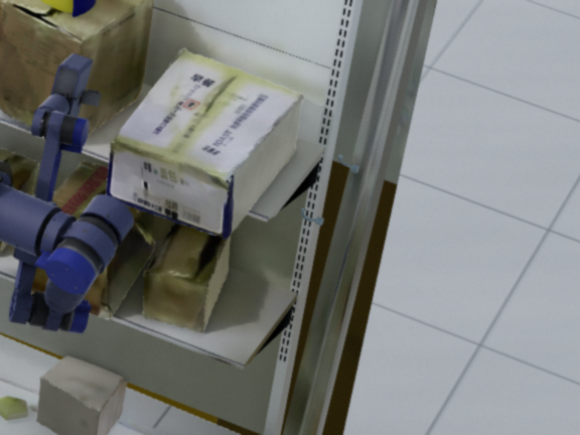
At what distance from the camera does the long grey structure near (349, 191) appear?
4.41 m.
Camera-to-point (297, 110) range?
4.31 m.
When you look at this picture and think about how far things are from the camera, which would you say is nearer, the brown box near (201, 269) or point (43, 203)?
Point (43, 203).
If I'm looking through this camera, how far away is the white cardboard box near (162, 163)?
4.08 m.
